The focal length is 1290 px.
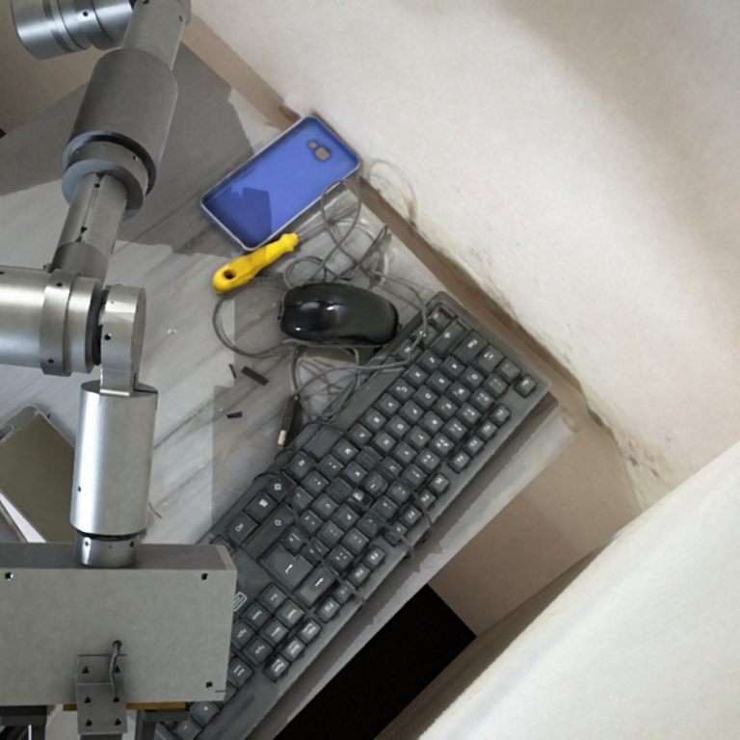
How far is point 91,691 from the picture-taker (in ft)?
2.42

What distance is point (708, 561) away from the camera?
1.960 feet

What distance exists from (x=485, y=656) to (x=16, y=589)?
0.69 m

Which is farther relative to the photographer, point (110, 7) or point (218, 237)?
point (218, 237)

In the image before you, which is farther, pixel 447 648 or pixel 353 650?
pixel 447 648

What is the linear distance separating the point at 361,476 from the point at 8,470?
282 millimetres

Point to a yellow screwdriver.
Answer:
(252, 264)

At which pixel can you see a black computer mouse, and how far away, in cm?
(365, 323), 109.5 cm

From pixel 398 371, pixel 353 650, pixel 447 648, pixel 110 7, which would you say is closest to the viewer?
pixel 110 7

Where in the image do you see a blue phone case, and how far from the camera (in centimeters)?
(256, 194), 116.4 centimeters

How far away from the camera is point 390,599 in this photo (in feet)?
3.44

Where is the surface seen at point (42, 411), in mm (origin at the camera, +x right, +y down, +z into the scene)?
(-268, 34, 1059)

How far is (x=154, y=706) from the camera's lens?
0.77 meters

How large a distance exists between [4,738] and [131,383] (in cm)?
38.3

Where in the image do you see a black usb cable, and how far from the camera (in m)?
(287, 412), 1.077 m

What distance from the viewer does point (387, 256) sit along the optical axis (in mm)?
1164

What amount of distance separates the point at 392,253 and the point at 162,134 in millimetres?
365

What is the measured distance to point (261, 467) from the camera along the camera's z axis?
3.516 ft

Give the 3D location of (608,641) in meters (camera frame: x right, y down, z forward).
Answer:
(0.119, 0.136, 0.646)

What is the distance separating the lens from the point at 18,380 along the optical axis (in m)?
1.06

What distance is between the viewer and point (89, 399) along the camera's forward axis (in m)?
0.72
